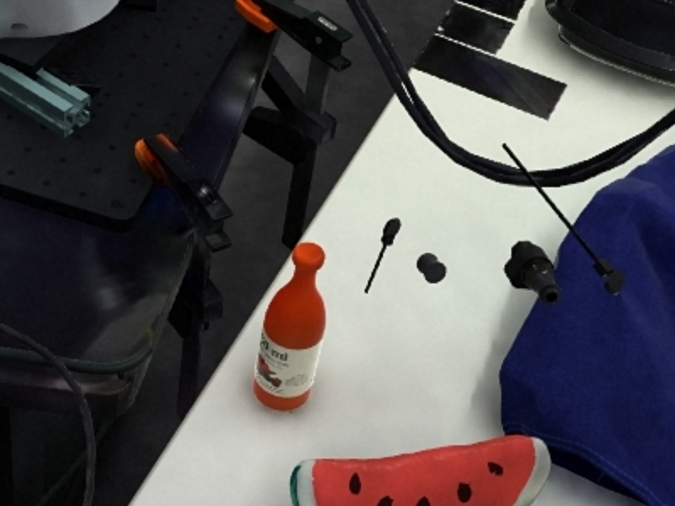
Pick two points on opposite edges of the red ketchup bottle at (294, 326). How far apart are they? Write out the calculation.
Real size ~ 3.2 cm
Edge pixels: (263, 320), (323, 332)
Apparent size = sqrt((323 - 263)**2 + (332 - 320)**2) = 61 px
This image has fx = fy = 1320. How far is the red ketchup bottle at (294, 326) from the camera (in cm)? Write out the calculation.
Depth = focal length * real size / apparent size = 1320 * 3.2 / 61 = 69.2 cm
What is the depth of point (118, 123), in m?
0.93
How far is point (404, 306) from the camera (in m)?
0.80
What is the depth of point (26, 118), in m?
0.92
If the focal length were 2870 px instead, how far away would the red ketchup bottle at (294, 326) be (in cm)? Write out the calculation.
Depth = focal length * real size / apparent size = 2870 * 3.2 / 61 = 150.6 cm
